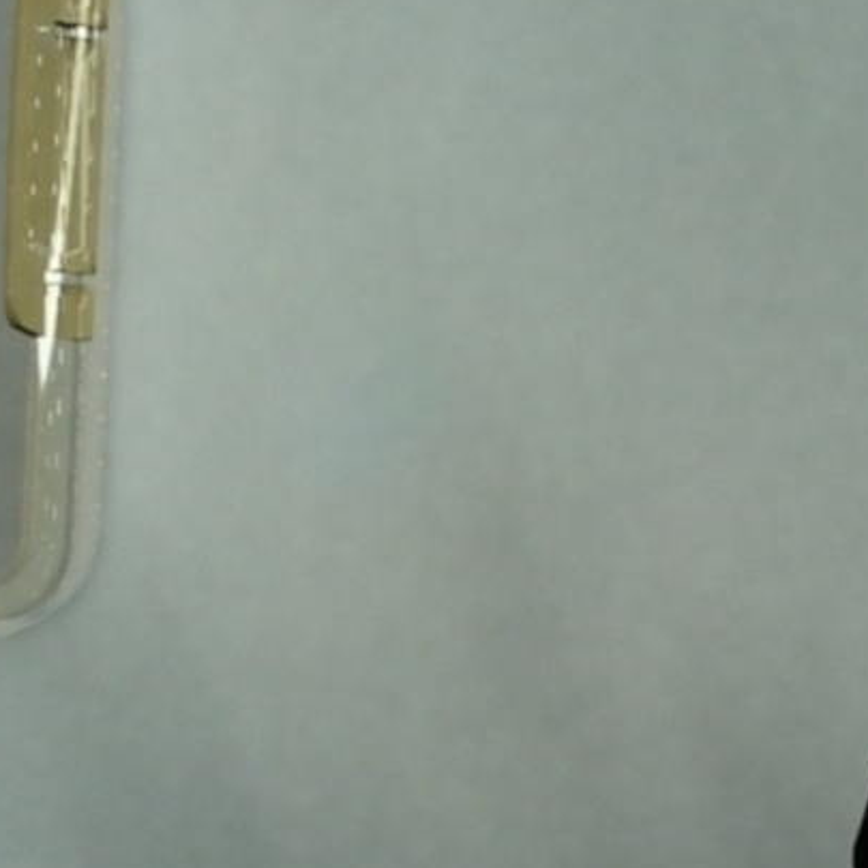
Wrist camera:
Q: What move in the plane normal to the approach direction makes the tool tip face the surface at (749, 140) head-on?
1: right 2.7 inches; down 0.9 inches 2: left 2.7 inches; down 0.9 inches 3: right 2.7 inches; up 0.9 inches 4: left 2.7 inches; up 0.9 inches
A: 3
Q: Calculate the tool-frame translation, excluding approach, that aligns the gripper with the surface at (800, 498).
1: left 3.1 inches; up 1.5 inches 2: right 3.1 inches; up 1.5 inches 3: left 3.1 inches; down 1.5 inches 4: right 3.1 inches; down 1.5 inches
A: 4
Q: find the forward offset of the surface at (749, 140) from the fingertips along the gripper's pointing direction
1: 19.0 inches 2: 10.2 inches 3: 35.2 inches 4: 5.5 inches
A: 4
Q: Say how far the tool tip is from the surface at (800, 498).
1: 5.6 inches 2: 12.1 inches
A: 1
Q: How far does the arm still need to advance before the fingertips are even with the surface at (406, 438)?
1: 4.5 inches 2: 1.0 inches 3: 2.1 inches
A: 1
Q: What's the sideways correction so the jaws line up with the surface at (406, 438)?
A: Right 0.2 inches.
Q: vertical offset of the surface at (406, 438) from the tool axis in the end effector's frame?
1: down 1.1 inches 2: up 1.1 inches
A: 1
